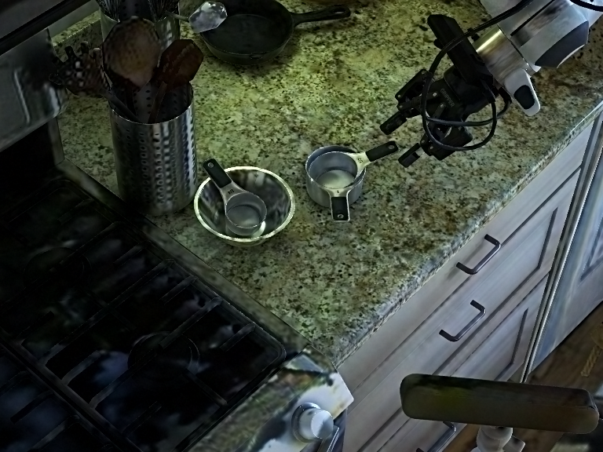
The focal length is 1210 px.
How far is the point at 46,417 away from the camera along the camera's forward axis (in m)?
1.50

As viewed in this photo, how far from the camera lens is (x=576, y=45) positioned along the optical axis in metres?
1.56

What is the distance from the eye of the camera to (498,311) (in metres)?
2.18

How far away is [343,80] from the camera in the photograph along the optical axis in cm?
192.8

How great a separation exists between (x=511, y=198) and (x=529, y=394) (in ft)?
2.50

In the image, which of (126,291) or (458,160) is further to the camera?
(458,160)

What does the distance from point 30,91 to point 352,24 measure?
628mm

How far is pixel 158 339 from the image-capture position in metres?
1.56

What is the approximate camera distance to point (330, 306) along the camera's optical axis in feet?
5.36

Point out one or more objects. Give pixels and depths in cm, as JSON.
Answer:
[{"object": "wooden pasta fork", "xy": [76, 71], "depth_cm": 155.3}, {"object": "reddish-brown utensil", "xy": [177, 68], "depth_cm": 164.4}, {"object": "cast iron stove grates", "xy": [64, 264], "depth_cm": 162.3}, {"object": "small metal measuring cup", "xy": [246, 218], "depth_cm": 171.5}, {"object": "large wooden spoon", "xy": [133, 72], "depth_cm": 163.8}]

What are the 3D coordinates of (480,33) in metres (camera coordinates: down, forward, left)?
(-0.320, 2.016, -0.298)

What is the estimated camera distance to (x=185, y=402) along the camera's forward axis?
4.975ft

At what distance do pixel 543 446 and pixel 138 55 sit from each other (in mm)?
1369

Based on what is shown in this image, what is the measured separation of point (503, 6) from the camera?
1.56 meters

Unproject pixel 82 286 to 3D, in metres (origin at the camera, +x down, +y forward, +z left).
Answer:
(0.079, 1.600, 0.289)

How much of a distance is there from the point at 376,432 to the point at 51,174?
0.69 meters

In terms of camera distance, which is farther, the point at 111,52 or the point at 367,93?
the point at 367,93
